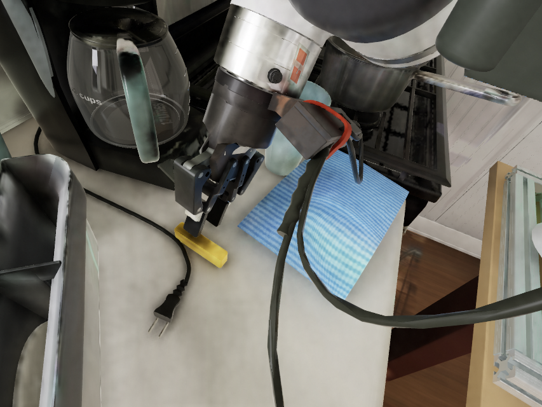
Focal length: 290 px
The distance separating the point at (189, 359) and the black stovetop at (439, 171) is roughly 0.466 meters.
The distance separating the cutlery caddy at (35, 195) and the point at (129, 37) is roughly 0.192 meters.
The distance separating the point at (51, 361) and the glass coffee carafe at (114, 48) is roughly 0.299 meters.
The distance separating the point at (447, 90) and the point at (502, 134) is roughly 0.284 meters.
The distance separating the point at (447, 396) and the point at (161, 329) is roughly 1.339 meters.
